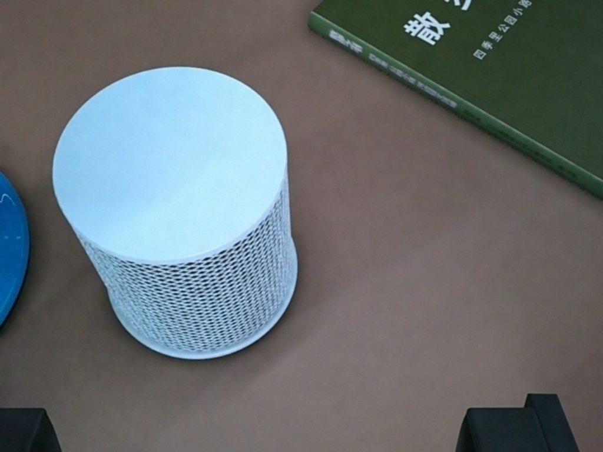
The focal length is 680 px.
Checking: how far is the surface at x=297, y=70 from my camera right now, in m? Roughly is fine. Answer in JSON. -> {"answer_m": 0.39}
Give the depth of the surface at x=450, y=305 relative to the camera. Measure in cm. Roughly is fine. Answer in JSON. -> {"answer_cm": 32}
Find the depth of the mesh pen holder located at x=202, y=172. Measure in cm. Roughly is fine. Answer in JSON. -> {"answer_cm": 24}
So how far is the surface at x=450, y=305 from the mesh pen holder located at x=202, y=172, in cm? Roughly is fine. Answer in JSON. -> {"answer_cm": 14}
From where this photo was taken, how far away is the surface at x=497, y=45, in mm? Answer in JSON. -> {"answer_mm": 386}
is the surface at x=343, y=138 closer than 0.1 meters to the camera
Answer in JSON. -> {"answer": false}
